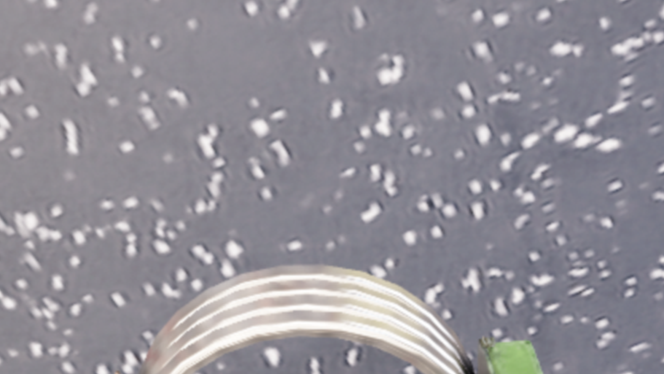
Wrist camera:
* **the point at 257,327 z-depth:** 0.139 meters.
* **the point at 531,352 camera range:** 0.151 meters.
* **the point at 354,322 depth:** 0.140 meters.
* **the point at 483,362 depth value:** 0.153 meters.
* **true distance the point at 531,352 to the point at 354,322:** 0.030 meters.
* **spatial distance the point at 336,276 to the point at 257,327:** 0.018 meters.
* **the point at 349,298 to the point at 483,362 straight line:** 0.025 meters.
